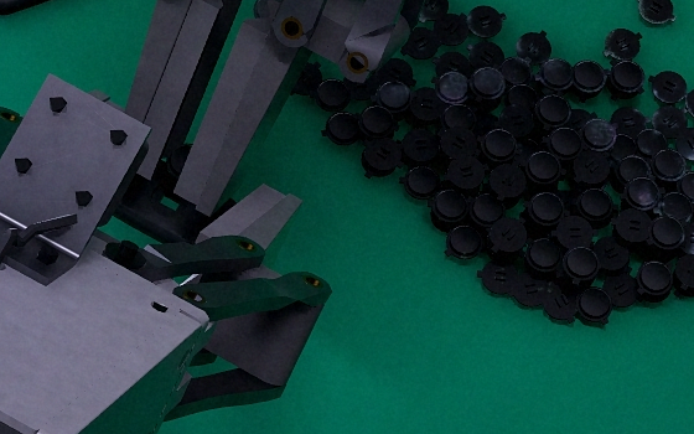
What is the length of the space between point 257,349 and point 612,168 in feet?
0.614

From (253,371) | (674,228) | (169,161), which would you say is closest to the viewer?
(253,371)

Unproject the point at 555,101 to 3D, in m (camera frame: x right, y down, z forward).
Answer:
(0.065, -0.036, 0.796)

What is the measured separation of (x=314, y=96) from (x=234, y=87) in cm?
12.7

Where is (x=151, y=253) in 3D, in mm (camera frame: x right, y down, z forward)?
(-47, 9, 622)

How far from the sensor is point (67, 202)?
58.4 cm

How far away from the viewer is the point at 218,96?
2.230ft

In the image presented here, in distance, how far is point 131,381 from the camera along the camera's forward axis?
54.4 centimetres

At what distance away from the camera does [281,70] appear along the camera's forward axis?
0.670 m

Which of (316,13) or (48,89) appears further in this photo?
(316,13)

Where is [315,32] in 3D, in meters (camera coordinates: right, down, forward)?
(-0.008, -0.048, 0.662)

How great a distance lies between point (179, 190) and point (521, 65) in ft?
0.524

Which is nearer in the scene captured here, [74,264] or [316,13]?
[74,264]

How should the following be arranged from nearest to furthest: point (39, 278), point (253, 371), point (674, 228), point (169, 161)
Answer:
point (39, 278) → point (253, 371) → point (169, 161) → point (674, 228)

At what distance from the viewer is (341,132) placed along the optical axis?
79.7 centimetres

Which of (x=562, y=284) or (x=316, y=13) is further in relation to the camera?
(x=562, y=284)

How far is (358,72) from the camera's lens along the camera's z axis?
2.156 feet

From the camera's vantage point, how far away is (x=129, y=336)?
0.563m

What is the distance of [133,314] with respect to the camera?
0.574 metres

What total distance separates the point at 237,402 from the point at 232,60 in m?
0.094

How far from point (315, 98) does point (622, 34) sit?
103mm

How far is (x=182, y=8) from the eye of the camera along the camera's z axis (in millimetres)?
673

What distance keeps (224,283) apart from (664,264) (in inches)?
8.13
